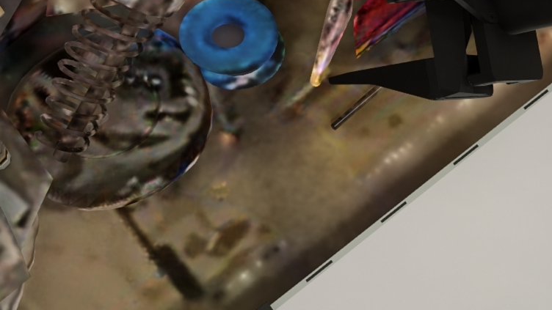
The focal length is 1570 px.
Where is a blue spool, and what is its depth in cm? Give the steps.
Position in the image: (250, 39)
Endpoints: (197, 65), (272, 15)
Size in the image = sqrt((272 - 197)^2 + (65 - 15)^2) = 90 px
Actual size ≈ 4.8 cm
Depth = focal length * actual size / size in the image = 1570 * 4.8 / 90 = 83.7 cm
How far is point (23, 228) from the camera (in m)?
0.748
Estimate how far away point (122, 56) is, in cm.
75.1
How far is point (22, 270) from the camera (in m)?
0.728
